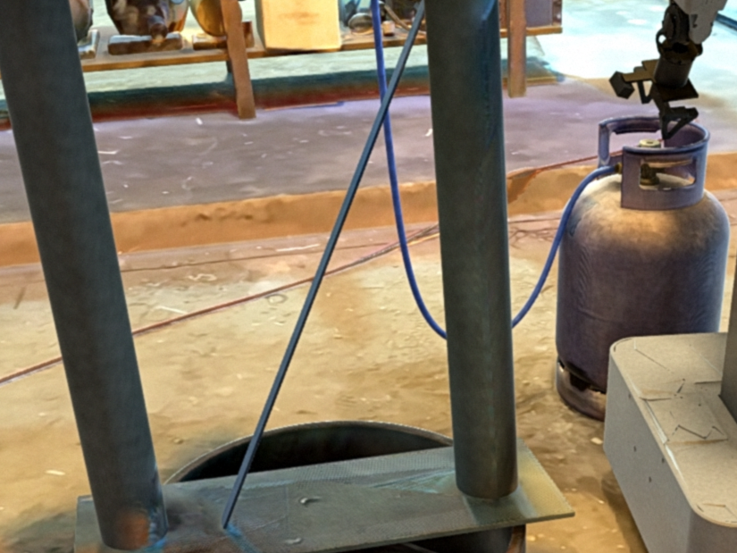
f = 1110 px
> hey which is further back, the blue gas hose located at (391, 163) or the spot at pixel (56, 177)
the blue gas hose located at (391, 163)
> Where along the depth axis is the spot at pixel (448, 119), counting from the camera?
approx. 1.25 metres
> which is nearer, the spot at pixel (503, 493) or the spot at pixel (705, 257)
the spot at pixel (503, 493)
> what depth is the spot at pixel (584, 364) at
approx. 2.04 metres
